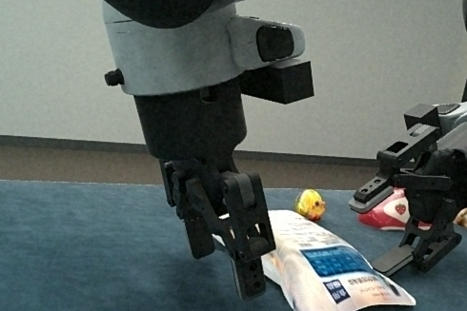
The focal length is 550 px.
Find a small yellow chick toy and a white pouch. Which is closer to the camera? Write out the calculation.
Small yellow chick toy: pixel (306, 201), depth ≈ 67.1 cm
White pouch: pixel (326, 273), depth ≈ 45.1 cm
Depths: 45.1 < 67.1
Closer to the camera: white pouch
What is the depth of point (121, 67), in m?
0.36
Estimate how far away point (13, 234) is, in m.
0.50
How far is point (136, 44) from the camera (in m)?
0.34
